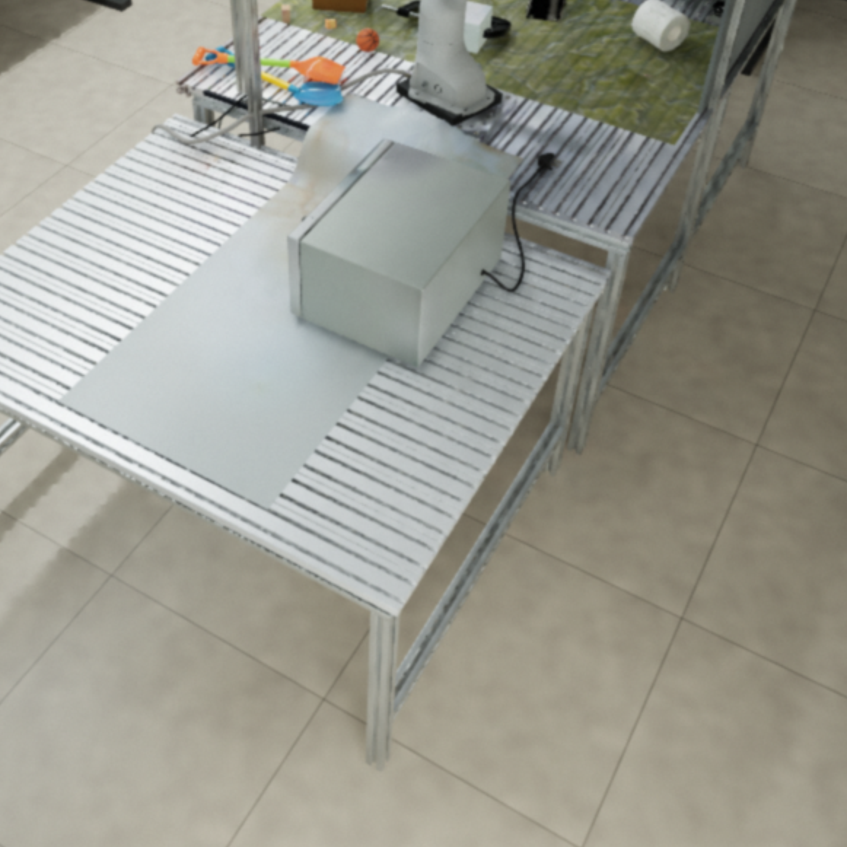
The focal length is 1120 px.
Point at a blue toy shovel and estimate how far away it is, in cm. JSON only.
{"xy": [325, 95], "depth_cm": 282.5}
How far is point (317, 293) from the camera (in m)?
2.305
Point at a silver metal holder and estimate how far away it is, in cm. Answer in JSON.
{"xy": [550, 3], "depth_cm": 317.9}
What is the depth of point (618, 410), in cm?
305.3
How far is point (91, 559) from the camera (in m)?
2.726
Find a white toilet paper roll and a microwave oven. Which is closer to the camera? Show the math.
White toilet paper roll: at (653, 12), depth ≈ 295.2 cm
Microwave oven: at (400, 226), depth ≈ 226.5 cm
Depths: 226.5 < 295.2
Closer to the camera: microwave oven
